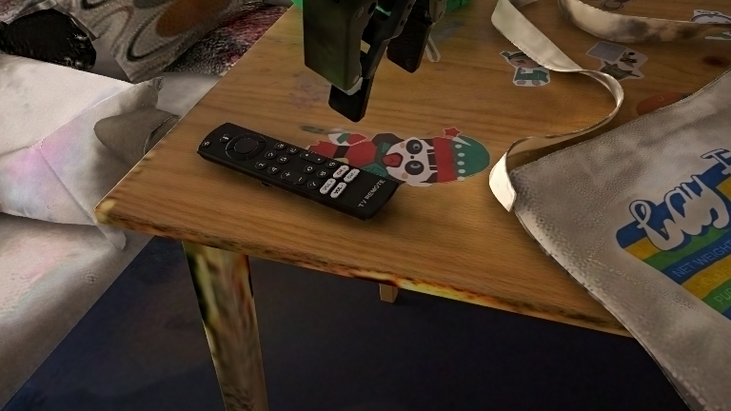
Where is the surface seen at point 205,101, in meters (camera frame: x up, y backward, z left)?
(0.086, -0.602, 0.133)

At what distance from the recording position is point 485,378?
3.285 ft

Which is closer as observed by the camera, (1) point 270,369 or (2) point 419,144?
(2) point 419,144

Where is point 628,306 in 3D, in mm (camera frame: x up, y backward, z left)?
(-55, -397, -144)

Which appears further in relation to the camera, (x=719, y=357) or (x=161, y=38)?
(x=161, y=38)

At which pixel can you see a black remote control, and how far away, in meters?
[317,186], 0.479 meters

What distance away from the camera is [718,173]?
467 millimetres

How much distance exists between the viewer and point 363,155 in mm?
529

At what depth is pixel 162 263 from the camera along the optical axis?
3.997ft

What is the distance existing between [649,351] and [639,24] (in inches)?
13.72

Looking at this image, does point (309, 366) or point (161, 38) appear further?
point (161, 38)

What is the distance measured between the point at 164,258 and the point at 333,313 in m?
0.324

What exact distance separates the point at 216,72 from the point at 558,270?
139.5 cm

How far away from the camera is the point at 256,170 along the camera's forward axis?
50.0 centimetres

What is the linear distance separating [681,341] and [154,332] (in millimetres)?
876

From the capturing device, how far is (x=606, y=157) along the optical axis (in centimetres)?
49.0

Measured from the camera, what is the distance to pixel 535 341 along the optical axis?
1.047m

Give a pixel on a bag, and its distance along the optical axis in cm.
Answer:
[644, 240], 44.0 cm

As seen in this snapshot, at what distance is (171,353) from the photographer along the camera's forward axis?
3.497 feet
